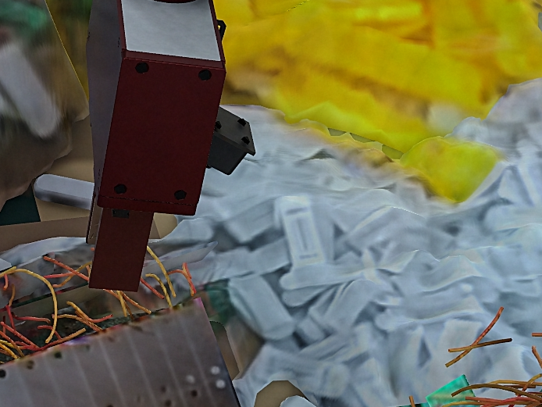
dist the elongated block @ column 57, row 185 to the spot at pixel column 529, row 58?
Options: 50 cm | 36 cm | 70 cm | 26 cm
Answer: 36 cm
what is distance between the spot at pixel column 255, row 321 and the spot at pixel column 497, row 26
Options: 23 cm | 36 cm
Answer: 36 cm
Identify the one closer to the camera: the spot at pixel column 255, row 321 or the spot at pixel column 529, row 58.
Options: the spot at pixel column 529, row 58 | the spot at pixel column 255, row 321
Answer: the spot at pixel column 255, row 321
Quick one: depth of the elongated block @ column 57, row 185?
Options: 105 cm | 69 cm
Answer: 105 cm
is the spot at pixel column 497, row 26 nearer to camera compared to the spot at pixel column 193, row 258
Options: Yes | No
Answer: No
